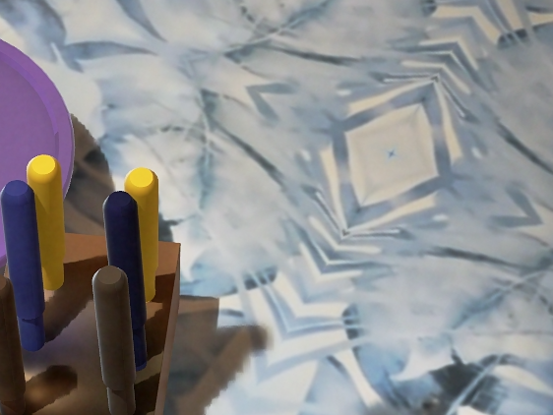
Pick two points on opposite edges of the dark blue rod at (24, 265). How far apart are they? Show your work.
Actual span: about 1.5 cm
Edges: (8, 267), (41, 264)
Apparent span = sqrt((41 - 8)^2 + (267 - 264)^2) = 33 px
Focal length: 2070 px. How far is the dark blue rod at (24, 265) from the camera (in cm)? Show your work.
Distance = focal length * actual span / apparent span = 2070 * 1.5 / 33 = 94.1 cm
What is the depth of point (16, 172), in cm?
100.3
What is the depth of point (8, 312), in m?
0.875
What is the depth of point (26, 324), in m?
0.941
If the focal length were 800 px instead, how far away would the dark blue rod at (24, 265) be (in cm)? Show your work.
Distance = focal length * actual span / apparent span = 800 * 1.5 / 33 = 36.4 cm
